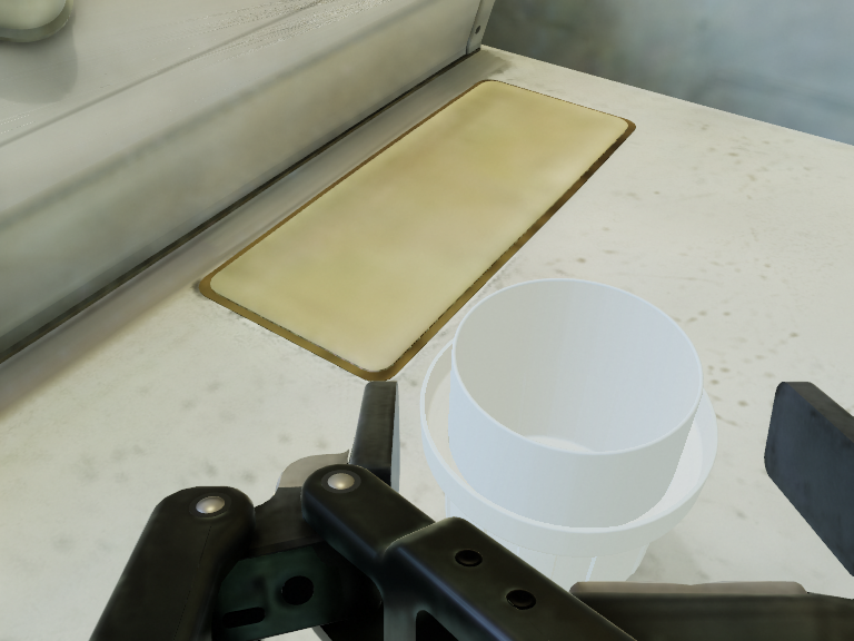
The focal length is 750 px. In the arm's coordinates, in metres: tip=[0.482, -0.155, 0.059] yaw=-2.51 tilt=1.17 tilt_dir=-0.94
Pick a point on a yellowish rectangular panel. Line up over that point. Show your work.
Yellowish rectangular panel: pixel (388, 228)
Going straight down, the gripper lands at: (546, 541)
Error right in the image ≈ -0.050 m
Error up in the image ≈ 0.149 m
Image right, in the arm's axes = (cos(yaw), sin(yaw)) = (cos(-2.51), sin(-2.51)) = (-0.807, -0.590)
Image up, in the arm's axes = (-sin(yaw), cos(yaw)) = (0.590, -0.807)
Move = error right * image right + error up * image up = -0.050 * (-0.807, -0.590) + 0.149 * (0.590, -0.807) = (0.128, -0.091) m
New position = tip + move = (0.482, -0.155) + (0.128, -0.091) = (0.610, -0.246) m
Distance to move = sqrt(0.128^2 + (-0.091)^2) = 0.157 m
Lined up to begin with (within 0.02 m)? 0.157 >= 0.02, so no
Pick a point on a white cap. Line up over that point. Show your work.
White cap: pixel (623, 424)
Going straight down, the gripper lands at: (546, 541)
Error right in the image ≈ 0.023 m
Error up in the image ≈ 0.026 m
Image right, in the arm's axes = (cos(yaw), sin(yaw)) = (cos(-2.51), sin(-2.51)) = (-0.807, -0.590)
Image up, in the arm's axes = (-sin(yaw), cos(yaw)) = (0.590, -0.807)
Move = error right * image right + error up * image up = 0.023 * (-0.807, -0.590) + 0.026 * (0.590, -0.807) = (-0.003, -0.035) m
New position = tip + move = (0.482, -0.155) + (-0.003, -0.035) = (0.479, -0.190) m
Distance to move = sqrt((-0.003)^2 + (-0.035)^2) = 0.035 m
Lined up to begin with (within 0.02 m)? 0.035 >= 0.02, so no
